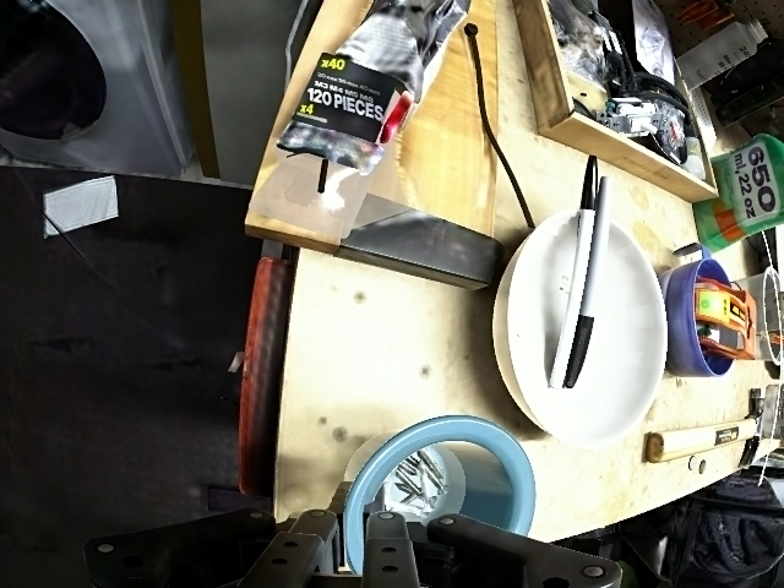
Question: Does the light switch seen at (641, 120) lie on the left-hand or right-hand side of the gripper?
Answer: Right, that's it.

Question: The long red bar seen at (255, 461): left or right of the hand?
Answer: From what I can see, left.

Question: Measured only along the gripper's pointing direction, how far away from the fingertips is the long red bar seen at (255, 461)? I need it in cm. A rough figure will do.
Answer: 6cm forward.

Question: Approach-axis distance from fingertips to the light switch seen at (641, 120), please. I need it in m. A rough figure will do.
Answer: 0.09m along the approach axis.

